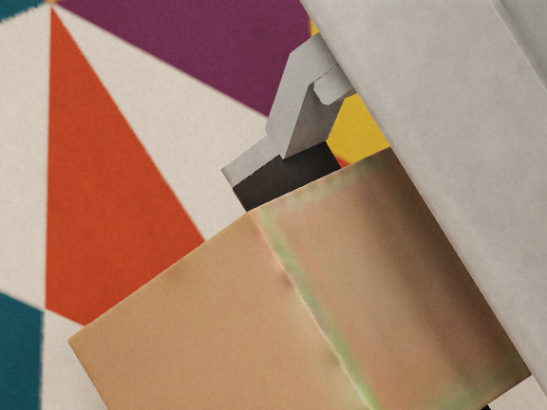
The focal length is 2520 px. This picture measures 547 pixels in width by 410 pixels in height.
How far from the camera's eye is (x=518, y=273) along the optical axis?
0.501 metres

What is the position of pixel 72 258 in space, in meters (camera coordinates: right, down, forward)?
(-0.048, 0.013, 0.606)

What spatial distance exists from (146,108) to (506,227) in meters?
0.176

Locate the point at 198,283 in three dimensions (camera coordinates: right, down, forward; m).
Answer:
(-0.015, 0.016, 0.519)

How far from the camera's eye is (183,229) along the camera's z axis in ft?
2.104

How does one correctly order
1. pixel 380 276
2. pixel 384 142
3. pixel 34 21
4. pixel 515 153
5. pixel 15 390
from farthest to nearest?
pixel 384 142 → pixel 34 21 → pixel 15 390 → pixel 380 276 → pixel 515 153

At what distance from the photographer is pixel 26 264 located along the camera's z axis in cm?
59.4

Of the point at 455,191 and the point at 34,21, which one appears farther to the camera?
the point at 34,21

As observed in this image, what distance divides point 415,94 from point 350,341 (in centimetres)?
5.2

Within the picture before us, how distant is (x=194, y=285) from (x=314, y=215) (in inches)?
1.14

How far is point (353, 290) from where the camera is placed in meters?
0.519

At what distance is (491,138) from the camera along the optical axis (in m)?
0.497

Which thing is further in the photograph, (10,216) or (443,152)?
(10,216)

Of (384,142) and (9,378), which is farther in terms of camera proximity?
(384,142)

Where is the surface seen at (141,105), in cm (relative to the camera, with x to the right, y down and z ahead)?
(-3.4, -2.6, 65.3)

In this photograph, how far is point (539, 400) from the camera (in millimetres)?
717

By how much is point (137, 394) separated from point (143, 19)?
163 millimetres

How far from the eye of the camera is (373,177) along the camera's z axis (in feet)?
1.783

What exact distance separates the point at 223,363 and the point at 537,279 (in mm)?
69

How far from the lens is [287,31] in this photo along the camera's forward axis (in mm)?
716

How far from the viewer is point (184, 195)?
648 mm

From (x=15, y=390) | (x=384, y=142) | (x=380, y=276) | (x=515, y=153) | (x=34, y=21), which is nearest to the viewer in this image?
(x=515, y=153)
